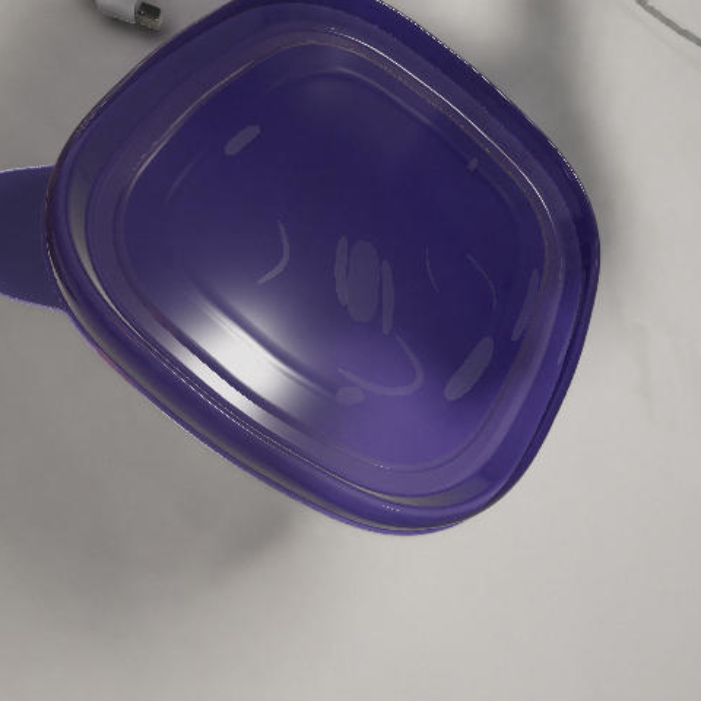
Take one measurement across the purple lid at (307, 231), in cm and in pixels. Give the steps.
True size ≈ 16.4 cm
Opposite edges: (111, 89), (557, 413)
Size in the image = √((557 - 111)² + (413 - 89)²) = 551 px
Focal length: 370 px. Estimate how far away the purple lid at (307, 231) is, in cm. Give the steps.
Distance = focal length · true size / size in the image = 370 · 16.4 / 551 = 11.0 cm
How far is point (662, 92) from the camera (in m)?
0.201
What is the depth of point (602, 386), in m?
0.140
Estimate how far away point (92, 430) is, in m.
0.092
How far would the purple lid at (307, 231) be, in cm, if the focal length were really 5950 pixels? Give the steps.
Distance = focal length · true size / size in the image = 5950 · 16.4 / 551 = 177.1 cm
